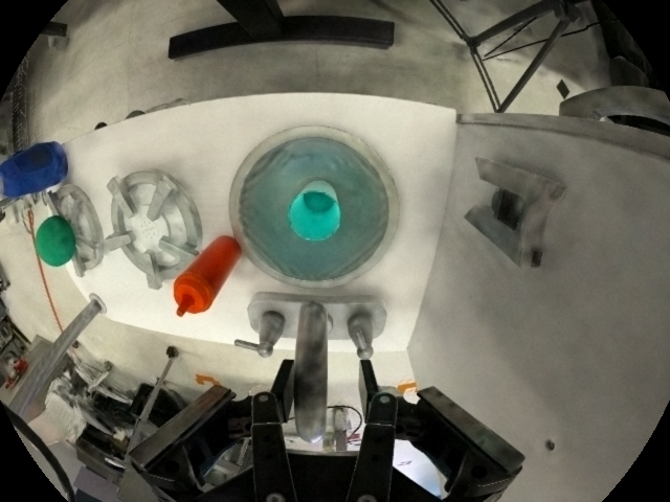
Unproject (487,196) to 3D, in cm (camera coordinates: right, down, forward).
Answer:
(11.0, -4.0, 15.7)

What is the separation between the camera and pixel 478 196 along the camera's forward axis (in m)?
0.17

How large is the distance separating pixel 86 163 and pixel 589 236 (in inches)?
17.71

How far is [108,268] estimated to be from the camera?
26.1 cm

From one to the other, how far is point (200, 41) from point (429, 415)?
810 millimetres

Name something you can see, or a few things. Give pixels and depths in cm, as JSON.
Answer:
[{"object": "red ketchup bottle", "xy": [198, 281], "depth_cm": 16.6}, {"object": "sink bowl", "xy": [274, 238], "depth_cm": 28.0}, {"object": "blue bottle", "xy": [63, 166], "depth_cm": 17.6}, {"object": "faucet handle", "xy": [364, 329], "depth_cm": 25.0}, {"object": "faucet spout", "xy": [314, 412], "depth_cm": 11.8}, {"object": "teal cup", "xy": [311, 208], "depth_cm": 29.1}]

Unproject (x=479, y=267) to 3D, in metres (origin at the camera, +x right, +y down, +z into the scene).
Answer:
(0.108, 0.012, 0.167)

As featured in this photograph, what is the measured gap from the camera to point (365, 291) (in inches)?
10.82

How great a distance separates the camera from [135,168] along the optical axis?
0.20 meters

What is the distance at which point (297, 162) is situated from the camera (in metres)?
0.26

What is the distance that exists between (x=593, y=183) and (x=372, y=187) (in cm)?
20.2

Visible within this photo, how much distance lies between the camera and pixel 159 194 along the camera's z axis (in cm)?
19.2

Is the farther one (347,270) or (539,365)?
(347,270)

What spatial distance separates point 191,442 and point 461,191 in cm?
24.6

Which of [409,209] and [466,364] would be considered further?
[409,209]

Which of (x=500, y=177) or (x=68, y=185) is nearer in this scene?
(x=500, y=177)

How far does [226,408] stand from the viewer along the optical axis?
8.9cm

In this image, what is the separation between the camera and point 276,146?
20.2 cm
